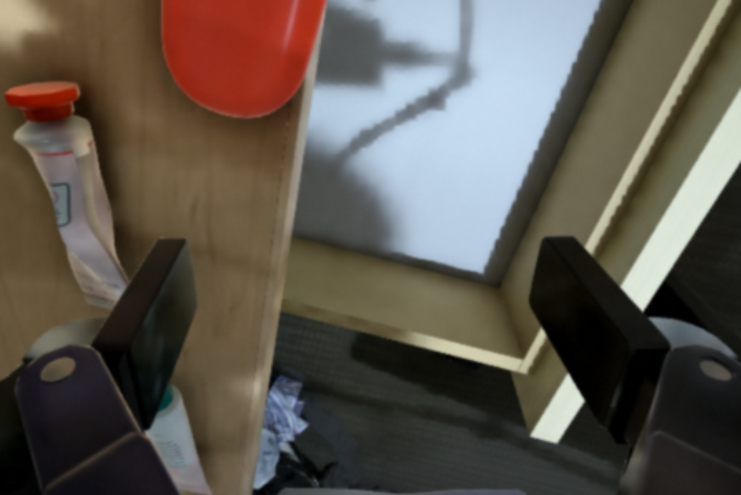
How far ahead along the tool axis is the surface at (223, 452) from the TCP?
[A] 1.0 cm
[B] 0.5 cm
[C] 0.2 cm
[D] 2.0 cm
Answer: D
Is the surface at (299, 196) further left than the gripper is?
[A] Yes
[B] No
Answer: A
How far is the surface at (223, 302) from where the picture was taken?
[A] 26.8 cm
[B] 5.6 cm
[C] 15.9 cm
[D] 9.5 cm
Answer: C
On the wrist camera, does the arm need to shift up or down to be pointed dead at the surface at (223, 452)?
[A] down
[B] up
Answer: A
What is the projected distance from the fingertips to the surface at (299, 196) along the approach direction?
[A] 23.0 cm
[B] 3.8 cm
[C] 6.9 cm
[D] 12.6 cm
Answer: A
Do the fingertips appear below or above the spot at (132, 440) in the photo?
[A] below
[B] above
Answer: B
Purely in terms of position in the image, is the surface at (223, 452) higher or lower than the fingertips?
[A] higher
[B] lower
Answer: B
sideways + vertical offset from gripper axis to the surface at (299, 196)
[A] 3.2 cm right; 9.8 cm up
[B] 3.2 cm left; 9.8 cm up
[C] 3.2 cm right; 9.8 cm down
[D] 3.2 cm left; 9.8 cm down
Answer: D
